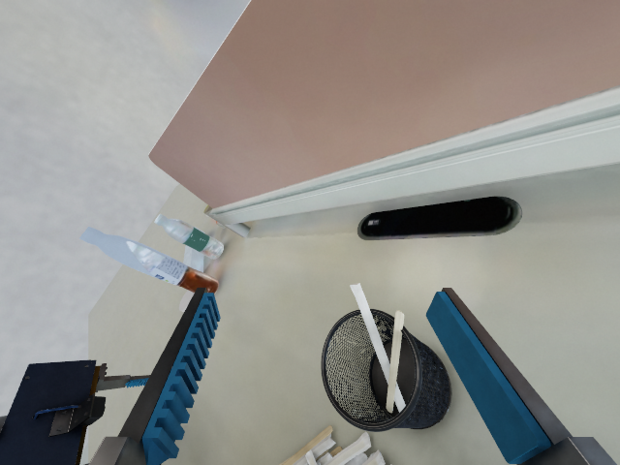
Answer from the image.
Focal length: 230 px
Please estimate how far the black mesh cup at pixel (x=418, y=395) lies ahead of the gripper tips along its pointing axis. Answer in a sentence.
Answer: In the pointing direction, the distance still to close between the jaws and the black mesh cup at pixel (x=418, y=395) is 0.008 meters.
How much reach is still needed along the approach axis to get level with the wrapped stick at pixel (x=357, y=449)? Answer in a sentence.
Answer: Moving straight along its axis, the tool tip reaches the level of the wrapped stick at pixel (x=357, y=449) after 0.014 meters.
Which direction and how far sideways to align the fingertips with the beige stick at pixel (x=397, y=324)? Answer in a sentence.
Answer: The left/right gap between the gripper fingers and the beige stick at pixel (x=397, y=324) measures 0.073 meters to the right.
How far must the jaws travel forward to reach the level of the beige stick at pixel (x=397, y=324)? Answer in a sentence.
Answer: The forward distance from the fingertips along the tool axis to the beige stick at pixel (x=397, y=324) is 0.054 meters.
how far do I still have to push forward to be even with the white wrapped stick at pixel (x=359, y=296)
Answer in a sentence.
Answer: Looking down the gripper's axis, the fingertips are behind the white wrapped stick at pixel (x=359, y=296) by 0.084 meters.
The gripper must shift which way to line up with the wrapped stick at pixel (x=357, y=449), left or right? Answer in a sentence.
Answer: The wrapped stick at pixel (x=357, y=449) lies to the gripper's right.
